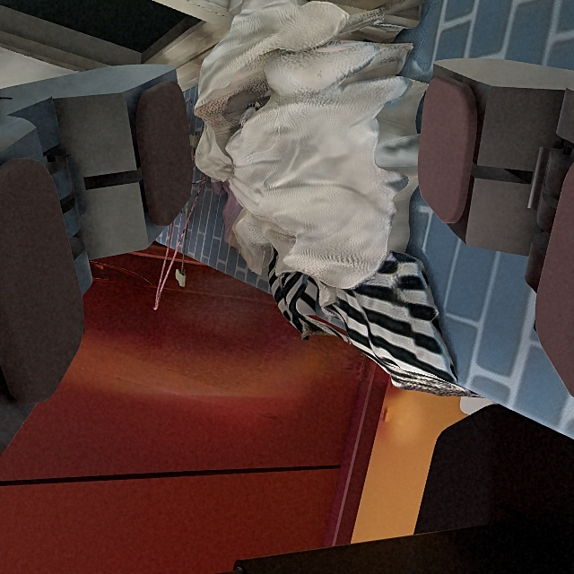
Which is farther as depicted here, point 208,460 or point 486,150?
point 208,460

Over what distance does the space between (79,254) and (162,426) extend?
134.6cm

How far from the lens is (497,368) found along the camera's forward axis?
0.364 m

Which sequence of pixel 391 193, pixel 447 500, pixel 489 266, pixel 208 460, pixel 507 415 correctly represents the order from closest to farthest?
1. pixel 489 266
2. pixel 391 193
3. pixel 507 415
4. pixel 447 500
5. pixel 208 460

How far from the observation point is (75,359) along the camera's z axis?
123.2 centimetres

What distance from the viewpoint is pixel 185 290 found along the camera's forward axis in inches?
52.15

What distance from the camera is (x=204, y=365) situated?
1.389 metres

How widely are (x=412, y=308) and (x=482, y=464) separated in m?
0.701

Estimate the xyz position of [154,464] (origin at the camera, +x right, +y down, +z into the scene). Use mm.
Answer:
(-341, 457, 1377)

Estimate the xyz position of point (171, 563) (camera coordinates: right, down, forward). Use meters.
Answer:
(-0.312, 0.750, 1.448)

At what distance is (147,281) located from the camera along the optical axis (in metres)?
1.275

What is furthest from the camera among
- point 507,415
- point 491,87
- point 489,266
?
point 507,415

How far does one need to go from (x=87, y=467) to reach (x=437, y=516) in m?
0.817

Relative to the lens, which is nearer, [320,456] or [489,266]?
[489,266]

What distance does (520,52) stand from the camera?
376 millimetres

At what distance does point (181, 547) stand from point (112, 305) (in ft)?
2.318

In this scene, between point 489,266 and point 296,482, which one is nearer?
point 489,266

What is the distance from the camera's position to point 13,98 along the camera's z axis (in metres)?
0.090

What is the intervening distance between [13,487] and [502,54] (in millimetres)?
1298

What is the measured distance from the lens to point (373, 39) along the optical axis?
20.25 inches

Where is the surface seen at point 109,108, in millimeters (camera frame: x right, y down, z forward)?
(-34, -34, 102)

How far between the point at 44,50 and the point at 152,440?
107.8cm

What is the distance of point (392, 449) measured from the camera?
1.572 metres
